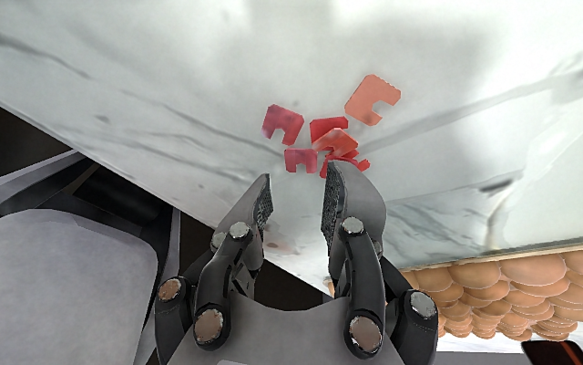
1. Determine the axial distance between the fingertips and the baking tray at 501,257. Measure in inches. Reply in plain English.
Projected onto the approach axis, the distance from the fingertips to the baking tray at 501,257 comes to 0.3 inches.
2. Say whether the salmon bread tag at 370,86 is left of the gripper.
no
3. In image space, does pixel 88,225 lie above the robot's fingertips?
No.
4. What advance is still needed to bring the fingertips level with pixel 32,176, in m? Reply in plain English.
Pixel 32,176 lies ahead of the gripper tips, along the gripper axis, by 0.066 meters.
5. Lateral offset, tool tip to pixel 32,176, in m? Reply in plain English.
The lateral shift required before the jaws line up with pixel 32,176 is 0.334 meters left.
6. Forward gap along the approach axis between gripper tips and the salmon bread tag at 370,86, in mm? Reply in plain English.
Along the gripper's pointing direction, the salmon bread tag at 370,86 lies ahead of the fingertips by 16 millimeters.
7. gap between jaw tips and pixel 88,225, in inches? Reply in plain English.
The gap from the gripper tips to pixel 88,225 is around 9.3 inches.
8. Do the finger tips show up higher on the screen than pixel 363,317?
Yes.
